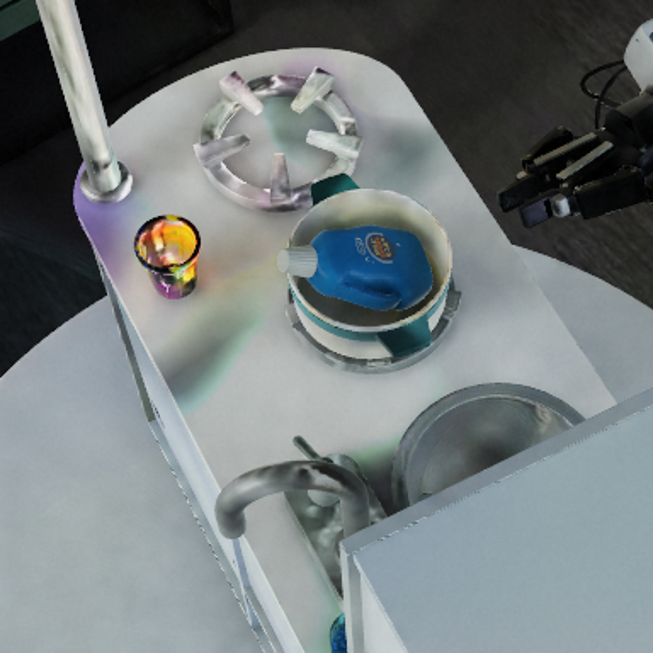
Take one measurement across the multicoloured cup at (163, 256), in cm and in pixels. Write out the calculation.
Physical size ≈ 4.8 cm
Edge pixels: (136, 256), (198, 256)
Size in pixels = 198 − 136 = 62 px
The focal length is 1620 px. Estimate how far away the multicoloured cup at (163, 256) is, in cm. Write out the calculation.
Distance from the camera = focal length × physical size / size in pixels = 1620 × 4.8 / 62 = 125.4 cm
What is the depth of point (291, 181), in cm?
133.9
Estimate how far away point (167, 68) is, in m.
2.889
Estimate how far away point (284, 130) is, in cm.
136.4
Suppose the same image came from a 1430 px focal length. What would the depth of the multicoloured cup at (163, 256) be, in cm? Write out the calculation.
Distance from the camera = focal length × physical size / size in pixels = 1430 × 4.8 / 62 = 110.7 cm
